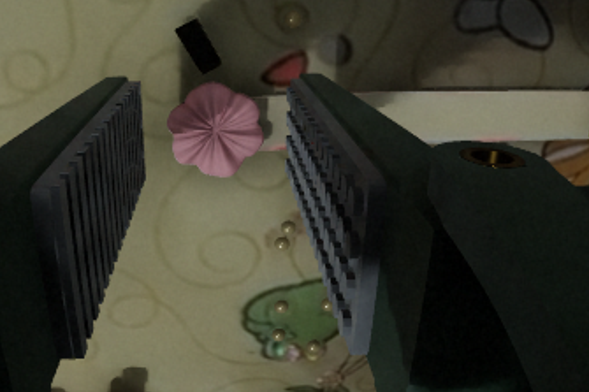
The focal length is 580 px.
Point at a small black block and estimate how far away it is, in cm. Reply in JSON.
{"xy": [197, 34], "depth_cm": 14.0}
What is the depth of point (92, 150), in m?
0.074
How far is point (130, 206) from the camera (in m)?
0.105
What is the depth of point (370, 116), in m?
0.081
